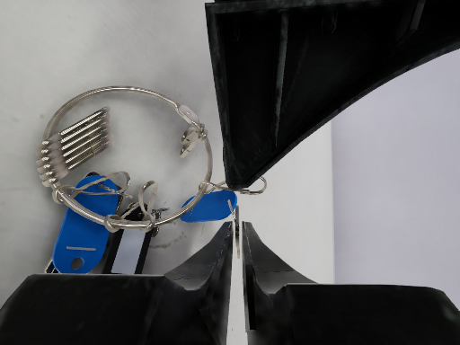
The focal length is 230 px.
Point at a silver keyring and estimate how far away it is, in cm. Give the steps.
Pixel: (59, 151)
Endpoints: (45, 185), (207, 131)
Size in the image = √((207 - 45)² + (185 - 131)²) = 171 px
True size ≈ 8.6 cm
Distance from the camera = focal length × true size / size in the image = 230 × 8.6 / 171 = 11.6 cm
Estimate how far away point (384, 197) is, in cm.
52.4
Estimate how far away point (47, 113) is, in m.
0.110
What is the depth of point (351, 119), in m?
0.655
